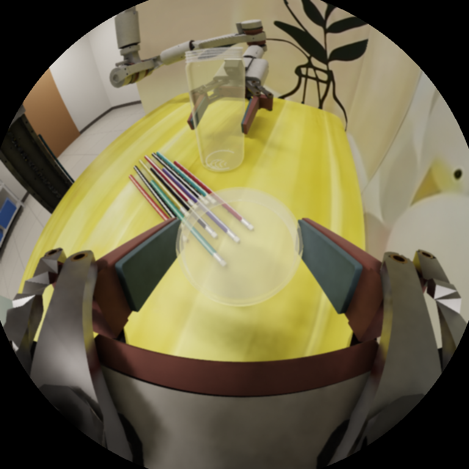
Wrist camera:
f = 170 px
Operator question: how far should I jog the arm left/right and up/down to center on the black pencil @ [171, 190]?
A. right: 97 millimeters, up: 20 millimeters
B. left: 97 millimeters, up: 20 millimeters
B
Operator question: how far should I jog the arm left/right and up/down to center on the clear plastic jar @ [217, 79]?
A. left: 23 millimeters, down: 145 millimeters
B. right: 23 millimeters, down: 145 millimeters
C. left: 23 millimeters, up: 145 millimeters
D. right: 23 millimeters, up: 145 millimeters
C
Operator question: how far should I jog the arm left/right and up/down to center on the teal pencil @ [173, 166]?
A. left: 109 millimeters, up: 58 millimeters
B. right: 109 millimeters, down: 58 millimeters
C. right: 109 millimeters, up: 58 millimeters
D. left: 109 millimeters, down: 58 millimeters
A
